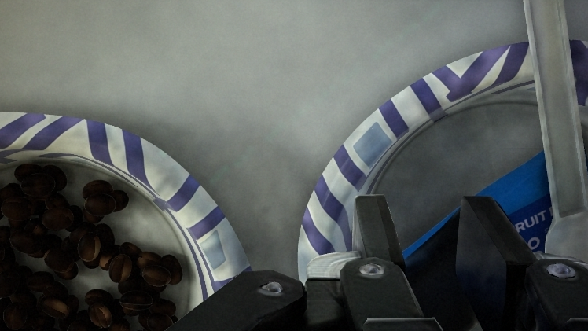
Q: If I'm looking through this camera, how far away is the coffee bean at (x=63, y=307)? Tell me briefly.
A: Somewhere near 24.9 centimeters.
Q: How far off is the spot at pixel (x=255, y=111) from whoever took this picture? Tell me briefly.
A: It's about 23.8 centimeters away.
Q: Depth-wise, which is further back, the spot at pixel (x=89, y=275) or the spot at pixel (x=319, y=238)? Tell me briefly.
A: I think the spot at pixel (x=89, y=275).
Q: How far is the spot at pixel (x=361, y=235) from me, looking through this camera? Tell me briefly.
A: Looks like 14.6 centimeters.
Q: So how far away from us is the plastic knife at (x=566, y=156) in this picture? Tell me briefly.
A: Roughly 21.2 centimeters from the viewpoint.
